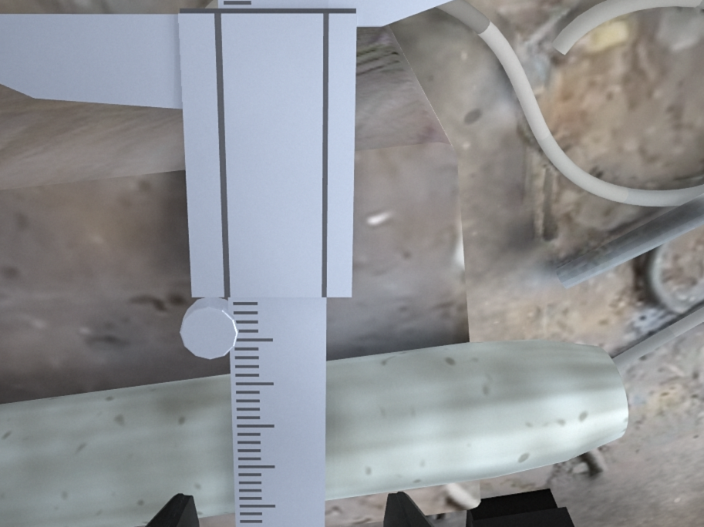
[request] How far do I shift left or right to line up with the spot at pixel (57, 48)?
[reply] left 4.3cm
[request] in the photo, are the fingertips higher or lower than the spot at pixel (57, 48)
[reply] lower
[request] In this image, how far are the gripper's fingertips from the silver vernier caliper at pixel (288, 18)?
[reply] 8.2cm
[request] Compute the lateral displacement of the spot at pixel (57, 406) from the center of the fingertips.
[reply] left 5.7cm
